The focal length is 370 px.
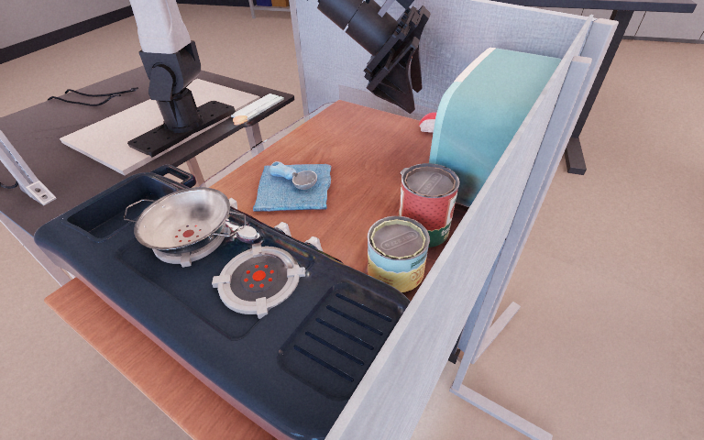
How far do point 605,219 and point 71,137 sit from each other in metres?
1.78

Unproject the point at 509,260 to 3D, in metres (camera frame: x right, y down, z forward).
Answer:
(0.273, 0.071, 0.634)

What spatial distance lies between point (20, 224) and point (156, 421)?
717 mm

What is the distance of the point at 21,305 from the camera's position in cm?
128.0

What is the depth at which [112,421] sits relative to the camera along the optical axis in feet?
3.25

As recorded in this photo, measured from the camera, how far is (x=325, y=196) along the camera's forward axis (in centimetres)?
51.9

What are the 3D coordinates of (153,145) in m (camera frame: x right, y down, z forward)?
(-0.346, -0.130, 0.636)

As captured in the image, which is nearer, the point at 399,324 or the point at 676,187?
the point at 399,324

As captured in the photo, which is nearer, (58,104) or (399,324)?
(399,324)

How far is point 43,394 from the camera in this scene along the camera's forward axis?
105.0 cm

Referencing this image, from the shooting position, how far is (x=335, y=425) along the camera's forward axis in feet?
0.41

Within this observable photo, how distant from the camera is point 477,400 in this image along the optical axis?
983 mm

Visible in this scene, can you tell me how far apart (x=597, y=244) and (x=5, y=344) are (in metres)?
2.10

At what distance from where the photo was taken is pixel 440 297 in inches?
7.99

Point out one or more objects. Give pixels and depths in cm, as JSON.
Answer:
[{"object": "silver metal wok", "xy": [195, 210], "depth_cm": 43.6}]

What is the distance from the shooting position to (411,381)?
0.23m

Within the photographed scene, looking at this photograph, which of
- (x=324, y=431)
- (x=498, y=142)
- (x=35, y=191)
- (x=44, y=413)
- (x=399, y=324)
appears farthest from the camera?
(x=44, y=413)

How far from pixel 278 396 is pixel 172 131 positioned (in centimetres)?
56.1
